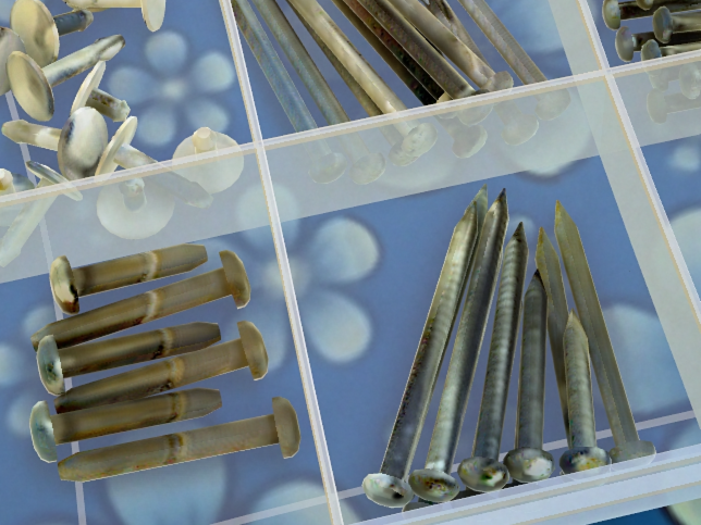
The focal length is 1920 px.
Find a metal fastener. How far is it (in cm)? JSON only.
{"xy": [107, 323], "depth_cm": 32.5}
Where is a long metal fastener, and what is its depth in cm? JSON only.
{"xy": [532, 469], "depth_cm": 30.0}
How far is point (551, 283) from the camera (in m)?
0.326
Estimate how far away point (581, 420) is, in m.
0.305
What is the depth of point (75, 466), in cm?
31.4
